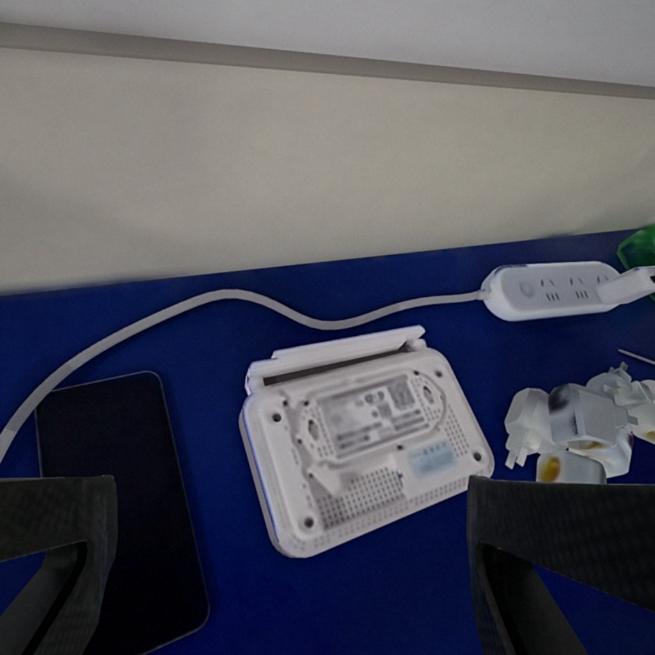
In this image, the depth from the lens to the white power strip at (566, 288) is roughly 19 inches.
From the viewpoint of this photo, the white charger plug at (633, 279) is 18 inches away.
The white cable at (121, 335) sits 13 inches from the camera.
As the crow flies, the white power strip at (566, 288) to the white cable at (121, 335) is 17 inches.
